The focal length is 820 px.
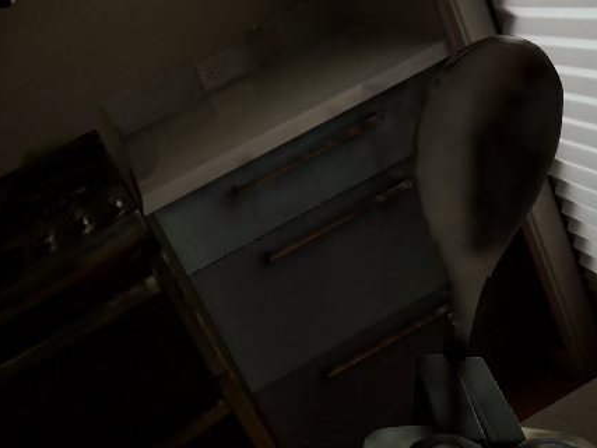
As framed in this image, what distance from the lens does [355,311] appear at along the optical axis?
1785 millimetres

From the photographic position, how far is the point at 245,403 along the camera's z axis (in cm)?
169.0

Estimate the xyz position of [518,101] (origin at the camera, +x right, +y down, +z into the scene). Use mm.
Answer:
(35, -20, 133)

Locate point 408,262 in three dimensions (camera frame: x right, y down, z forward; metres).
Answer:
(0.240, 0.084, 1.788)

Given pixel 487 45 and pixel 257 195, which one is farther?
pixel 257 195

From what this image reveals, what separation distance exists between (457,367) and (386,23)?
1856mm

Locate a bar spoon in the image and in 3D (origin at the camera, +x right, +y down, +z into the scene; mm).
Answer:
(512, 88), at (34, -22, 131)

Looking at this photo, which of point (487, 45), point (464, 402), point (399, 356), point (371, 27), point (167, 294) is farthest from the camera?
point (371, 27)

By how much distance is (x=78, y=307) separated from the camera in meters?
1.536

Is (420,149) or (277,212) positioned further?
(277,212)

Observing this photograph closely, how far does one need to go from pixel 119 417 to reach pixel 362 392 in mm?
544

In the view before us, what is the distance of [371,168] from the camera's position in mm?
1706

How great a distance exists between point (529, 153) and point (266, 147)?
4.876 feet

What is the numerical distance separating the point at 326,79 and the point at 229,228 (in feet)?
1.303

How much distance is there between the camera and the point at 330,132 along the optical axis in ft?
5.452

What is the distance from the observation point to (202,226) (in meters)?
1.643

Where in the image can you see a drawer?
(308, 311)

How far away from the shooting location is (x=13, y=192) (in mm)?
1894

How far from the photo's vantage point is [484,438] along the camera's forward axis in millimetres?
130
